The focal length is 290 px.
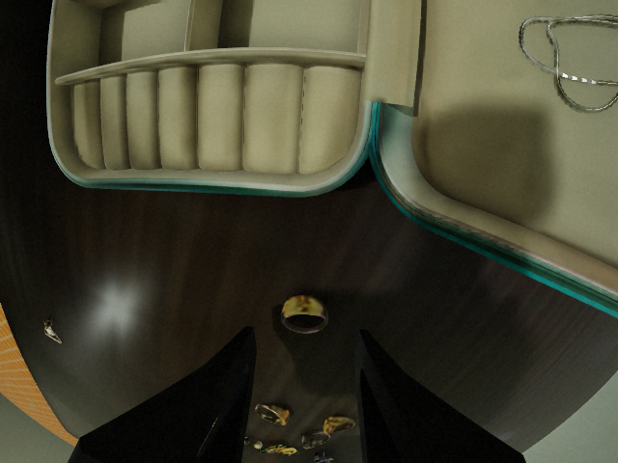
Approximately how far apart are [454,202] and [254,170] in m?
0.051

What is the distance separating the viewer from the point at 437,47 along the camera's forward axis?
56mm

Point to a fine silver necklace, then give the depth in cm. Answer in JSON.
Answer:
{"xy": [600, 109], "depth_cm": 3.2}

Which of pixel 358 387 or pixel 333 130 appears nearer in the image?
pixel 333 130

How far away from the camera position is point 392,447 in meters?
0.074

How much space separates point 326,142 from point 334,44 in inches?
1.31

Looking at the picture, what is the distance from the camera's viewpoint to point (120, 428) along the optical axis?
0.127ft

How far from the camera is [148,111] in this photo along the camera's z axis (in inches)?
2.62

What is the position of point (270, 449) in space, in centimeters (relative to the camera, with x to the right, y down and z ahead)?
(-2.8, 15.9, 17.0)

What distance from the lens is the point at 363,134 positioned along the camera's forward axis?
6.2 centimetres

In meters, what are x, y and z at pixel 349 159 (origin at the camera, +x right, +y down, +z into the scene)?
(0.009, -0.017, 0.066)

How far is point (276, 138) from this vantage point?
0.229 ft

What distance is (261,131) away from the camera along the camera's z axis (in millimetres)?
69

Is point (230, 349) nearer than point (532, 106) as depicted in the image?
No

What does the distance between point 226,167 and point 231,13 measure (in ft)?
0.162

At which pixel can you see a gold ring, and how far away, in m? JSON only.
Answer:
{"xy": [320, 310], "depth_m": 0.110}

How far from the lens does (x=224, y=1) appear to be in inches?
2.63

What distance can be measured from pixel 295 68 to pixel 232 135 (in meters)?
0.023
